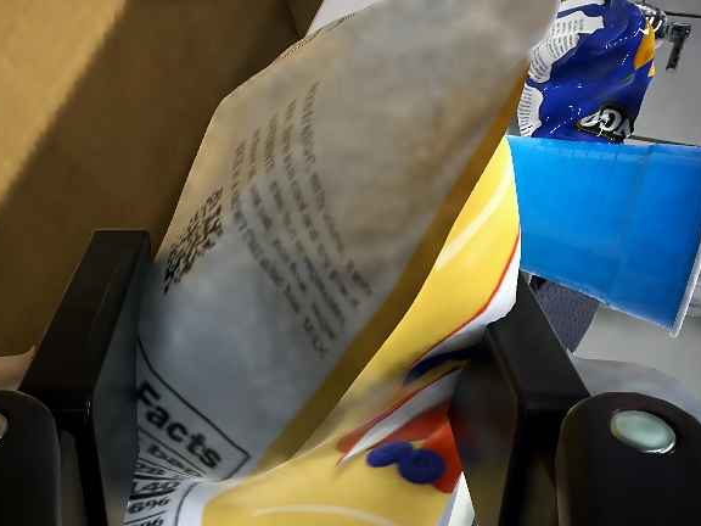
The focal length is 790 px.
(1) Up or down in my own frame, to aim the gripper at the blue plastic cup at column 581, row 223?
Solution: Down
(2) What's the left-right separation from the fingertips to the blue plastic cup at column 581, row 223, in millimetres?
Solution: Right 134 mm
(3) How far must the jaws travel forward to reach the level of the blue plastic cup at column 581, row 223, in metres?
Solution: Approx. 0.228 m
